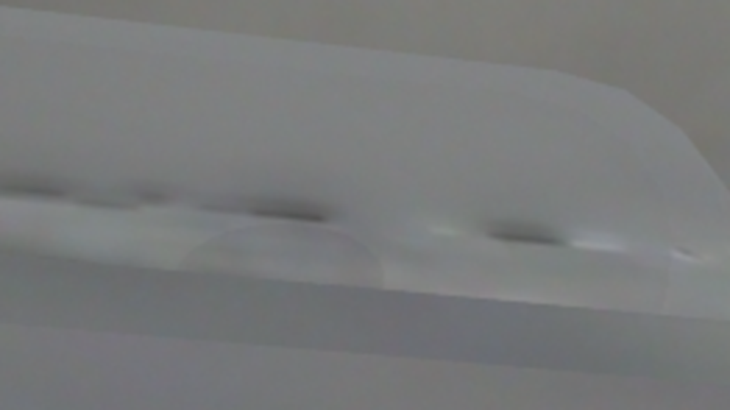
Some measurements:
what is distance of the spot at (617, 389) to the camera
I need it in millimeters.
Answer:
50 millimetres or so.
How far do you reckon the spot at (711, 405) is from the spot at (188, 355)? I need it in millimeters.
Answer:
~18 millimetres
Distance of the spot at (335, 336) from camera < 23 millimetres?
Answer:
no
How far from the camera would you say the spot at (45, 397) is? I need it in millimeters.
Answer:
That's 48 millimetres.
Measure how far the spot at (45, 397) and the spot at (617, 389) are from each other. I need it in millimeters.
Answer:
Roughly 19 millimetres in a straight line.
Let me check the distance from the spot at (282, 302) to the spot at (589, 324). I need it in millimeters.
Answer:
Approximately 11 millimetres.
